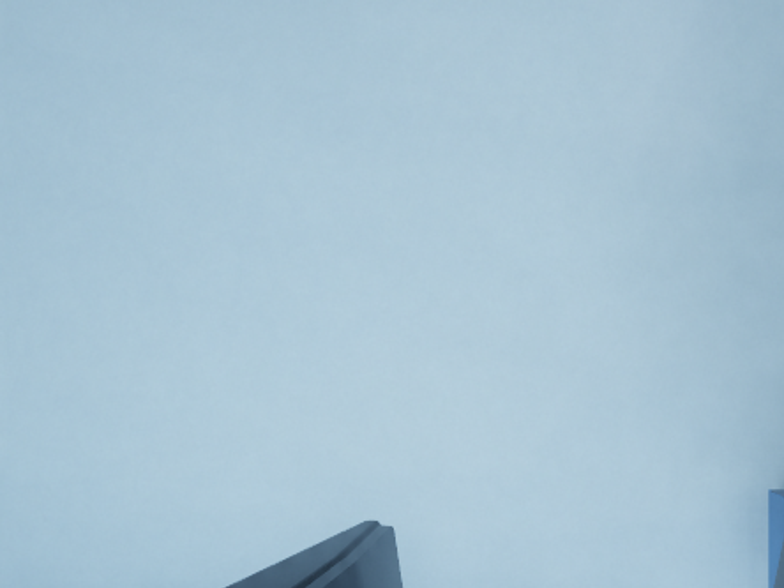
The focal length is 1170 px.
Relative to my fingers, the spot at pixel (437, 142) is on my left.
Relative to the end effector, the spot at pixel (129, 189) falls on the left.
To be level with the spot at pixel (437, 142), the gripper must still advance 0.06 metres.
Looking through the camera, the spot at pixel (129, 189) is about 0.15 metres away.
